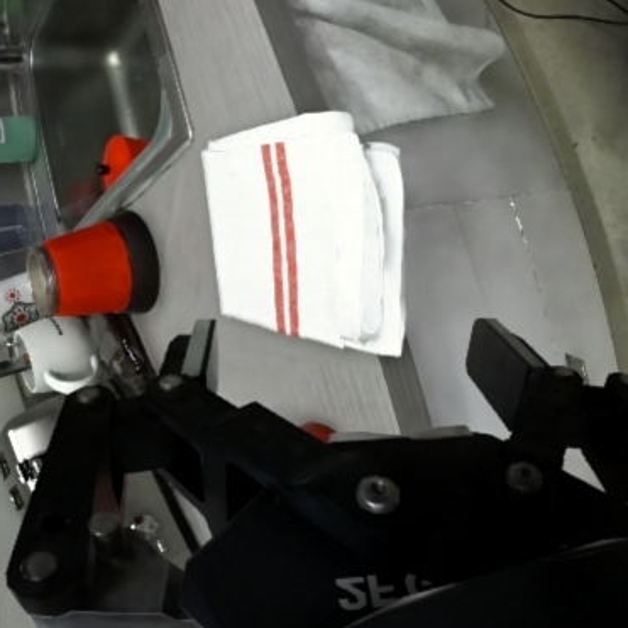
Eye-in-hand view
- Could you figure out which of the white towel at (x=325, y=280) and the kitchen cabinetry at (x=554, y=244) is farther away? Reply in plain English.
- The kitchen cabinetry sits farther back.
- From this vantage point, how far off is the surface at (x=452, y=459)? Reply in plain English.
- Approximately 92 millimetres.
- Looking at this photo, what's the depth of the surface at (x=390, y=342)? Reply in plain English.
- It's roughly 316 millimetres from the lens.
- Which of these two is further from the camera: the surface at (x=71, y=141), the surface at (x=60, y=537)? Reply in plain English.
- I'd go with the surface at (x=71, y=141).
